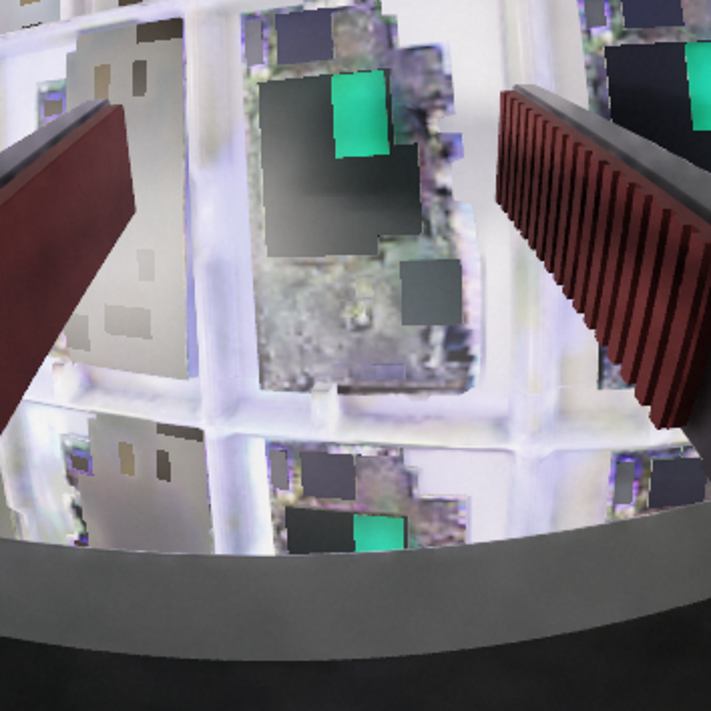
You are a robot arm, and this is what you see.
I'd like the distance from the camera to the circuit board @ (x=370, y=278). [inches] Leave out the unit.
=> 6.0
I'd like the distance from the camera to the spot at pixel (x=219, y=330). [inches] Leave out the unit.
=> 6.4
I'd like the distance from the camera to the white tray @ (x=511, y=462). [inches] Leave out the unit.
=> 6.1
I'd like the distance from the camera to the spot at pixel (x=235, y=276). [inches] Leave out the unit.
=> 6.4
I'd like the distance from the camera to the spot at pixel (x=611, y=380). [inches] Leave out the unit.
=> 5.7
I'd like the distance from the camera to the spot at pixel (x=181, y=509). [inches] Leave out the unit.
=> 7.1
